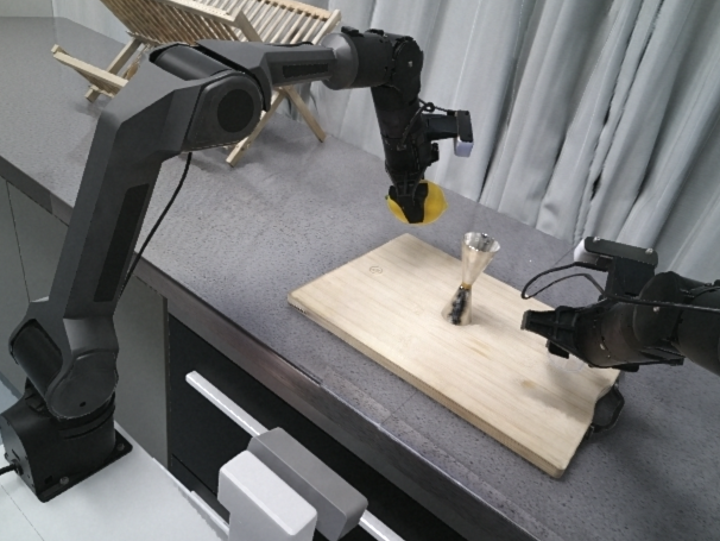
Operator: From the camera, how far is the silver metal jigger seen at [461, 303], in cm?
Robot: around 68.0 centimetres
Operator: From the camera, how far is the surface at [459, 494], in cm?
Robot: around 51.1 centimetres
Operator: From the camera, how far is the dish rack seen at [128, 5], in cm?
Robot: around 106.9 centimetres
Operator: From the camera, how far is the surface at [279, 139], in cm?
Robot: around 120.2 centimetres
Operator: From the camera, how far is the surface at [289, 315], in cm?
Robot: around 67.8 centimetres
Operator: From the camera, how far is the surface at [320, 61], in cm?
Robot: around 53.9 centimetres
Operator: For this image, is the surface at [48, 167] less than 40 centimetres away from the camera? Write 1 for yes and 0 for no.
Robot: 0
